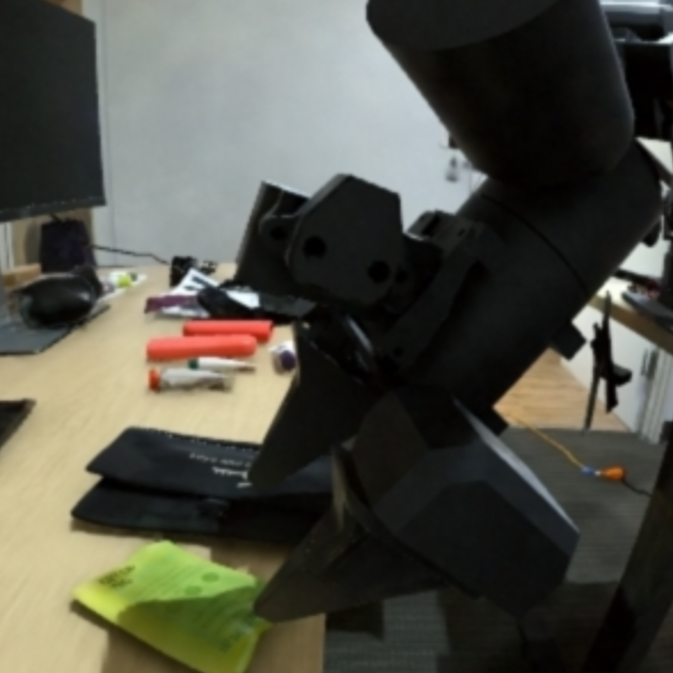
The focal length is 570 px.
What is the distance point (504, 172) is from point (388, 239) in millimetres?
41

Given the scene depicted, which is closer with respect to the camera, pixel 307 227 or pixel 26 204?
pixel 307 227

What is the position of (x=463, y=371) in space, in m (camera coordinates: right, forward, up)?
(0.041, 0.179, -0.010)

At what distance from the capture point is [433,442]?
0.118m

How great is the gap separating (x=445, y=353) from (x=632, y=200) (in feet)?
0.275

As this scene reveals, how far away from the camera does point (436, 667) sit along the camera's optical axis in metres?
1.057

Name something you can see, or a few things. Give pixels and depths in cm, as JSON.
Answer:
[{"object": "yellow-green packet", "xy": [214, 632], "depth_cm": 20.7}, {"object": "black monitor", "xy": [21, 69], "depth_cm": 64.8}]

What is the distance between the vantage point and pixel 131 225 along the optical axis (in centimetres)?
199.4

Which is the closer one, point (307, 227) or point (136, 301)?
point (307, 227)

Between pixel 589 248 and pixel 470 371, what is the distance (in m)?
0.057

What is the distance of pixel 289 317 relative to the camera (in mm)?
748

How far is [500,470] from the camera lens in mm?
118

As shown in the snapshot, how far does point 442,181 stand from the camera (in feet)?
6.435

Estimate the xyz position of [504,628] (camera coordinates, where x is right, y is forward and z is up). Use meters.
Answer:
(0.420, 1.176, -0.666)

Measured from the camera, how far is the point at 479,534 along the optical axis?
118mm

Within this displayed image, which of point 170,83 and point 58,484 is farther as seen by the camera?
point 170,83

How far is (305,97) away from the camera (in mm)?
1881

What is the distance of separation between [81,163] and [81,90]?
130 millimetres
